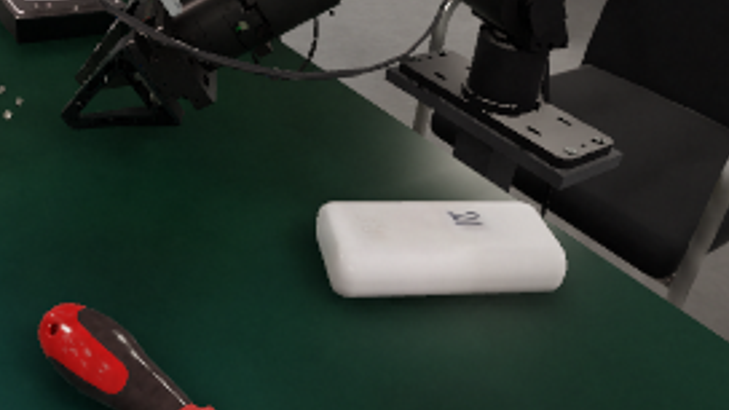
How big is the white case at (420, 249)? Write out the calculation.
True span ≈ 14.9 cm
Edge pixels: (318, 249), (562, 249)
Span in the image = 562 - 318 = 244 px
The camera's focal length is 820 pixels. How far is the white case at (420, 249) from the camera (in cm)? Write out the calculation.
Depth = focal length · true span / span in the image = 820 · 14.9 / 244 = 50.1 cm
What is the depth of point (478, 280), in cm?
48.2
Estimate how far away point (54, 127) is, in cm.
60.5
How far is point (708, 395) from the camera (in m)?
0.449
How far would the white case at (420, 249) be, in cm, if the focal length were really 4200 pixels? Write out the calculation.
Depth = focal length · true span / span in the image = 4200 · 14.9 / 244 = 256.5 cm
